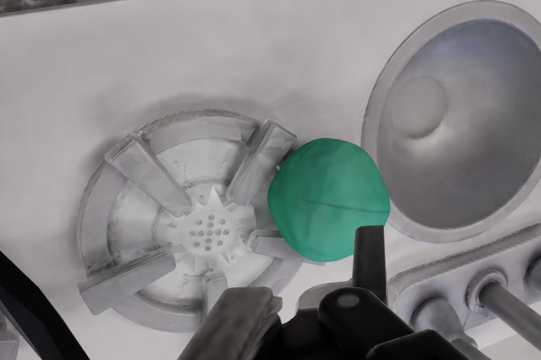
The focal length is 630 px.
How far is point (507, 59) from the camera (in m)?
0.452
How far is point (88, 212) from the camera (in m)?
0.316
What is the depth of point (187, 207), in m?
0.324
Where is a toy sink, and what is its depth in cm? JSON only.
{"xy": [430, 111], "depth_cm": 47.8}
